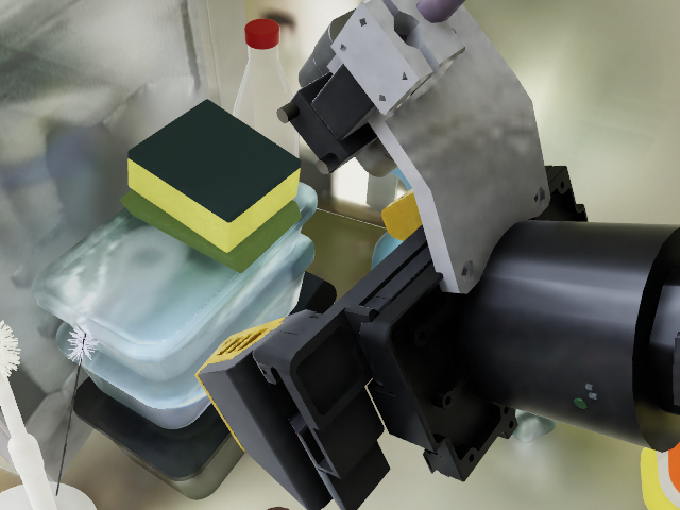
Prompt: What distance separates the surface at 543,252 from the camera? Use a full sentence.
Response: Relative to the camera, the surface at 543,252 sits at a depth of 15.1cm.

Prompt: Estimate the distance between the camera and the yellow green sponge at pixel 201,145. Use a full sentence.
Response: The yellow green sponge at pixel 201,145 lies at roughly 40.1cm from the camera.

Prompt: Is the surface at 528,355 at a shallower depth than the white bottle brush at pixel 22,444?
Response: yes

